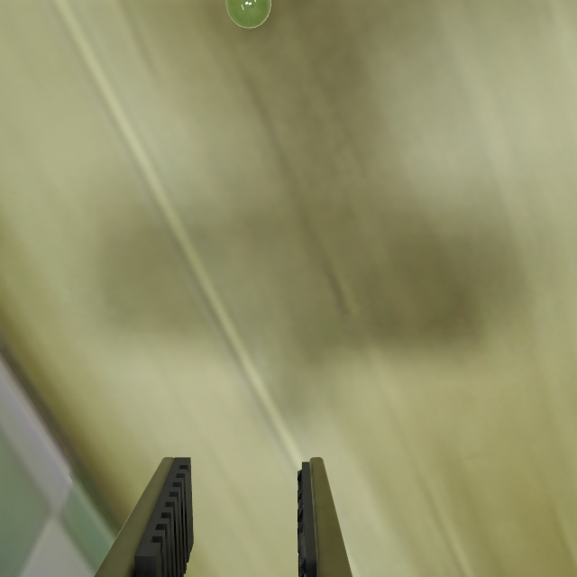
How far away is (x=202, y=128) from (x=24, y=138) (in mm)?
68

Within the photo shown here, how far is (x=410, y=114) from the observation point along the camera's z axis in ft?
0.620

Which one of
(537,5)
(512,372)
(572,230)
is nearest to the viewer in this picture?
(537,5)

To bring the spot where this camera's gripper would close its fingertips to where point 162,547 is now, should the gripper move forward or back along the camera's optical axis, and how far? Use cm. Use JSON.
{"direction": "back", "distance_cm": 3.3}

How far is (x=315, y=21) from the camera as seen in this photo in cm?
18.3

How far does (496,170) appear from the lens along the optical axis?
19.2cm

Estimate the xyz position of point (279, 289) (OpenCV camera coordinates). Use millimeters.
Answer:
(-3, 1, 216)

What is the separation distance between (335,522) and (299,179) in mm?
123

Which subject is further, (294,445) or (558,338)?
(294,445)

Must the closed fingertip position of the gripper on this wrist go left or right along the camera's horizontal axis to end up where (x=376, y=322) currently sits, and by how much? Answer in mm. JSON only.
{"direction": "right", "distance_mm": 46}

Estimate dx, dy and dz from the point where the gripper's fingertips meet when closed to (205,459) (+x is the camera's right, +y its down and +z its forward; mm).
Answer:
(-25, 21, 103)

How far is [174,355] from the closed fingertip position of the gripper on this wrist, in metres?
0.098

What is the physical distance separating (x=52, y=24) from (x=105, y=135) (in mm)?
40

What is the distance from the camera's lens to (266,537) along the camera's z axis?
0.842 ft

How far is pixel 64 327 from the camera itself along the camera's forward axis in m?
0.233

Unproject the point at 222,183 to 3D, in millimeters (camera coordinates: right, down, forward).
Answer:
(-24, -39, 205)

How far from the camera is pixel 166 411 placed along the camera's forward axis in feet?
0.789

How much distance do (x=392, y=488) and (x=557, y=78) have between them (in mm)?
170

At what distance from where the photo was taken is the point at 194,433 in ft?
0.795

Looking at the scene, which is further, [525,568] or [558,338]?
[525,568]

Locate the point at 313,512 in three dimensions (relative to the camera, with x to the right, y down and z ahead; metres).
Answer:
(0.005, 0.048, 0.119)

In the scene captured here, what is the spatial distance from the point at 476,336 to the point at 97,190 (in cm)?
15.4

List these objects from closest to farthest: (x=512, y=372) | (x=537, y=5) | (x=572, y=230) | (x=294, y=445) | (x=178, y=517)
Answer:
1. (x=178, y=517)
2. (x=537, y=5)
3. (x=572, y=230)
4. (x=512, y=372)
5. (x=294, y=445)

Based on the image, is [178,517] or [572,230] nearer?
[178,517]

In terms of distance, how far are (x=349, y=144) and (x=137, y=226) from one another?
0.086 meters

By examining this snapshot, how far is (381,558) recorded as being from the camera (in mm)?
252

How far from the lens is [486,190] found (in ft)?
0.637
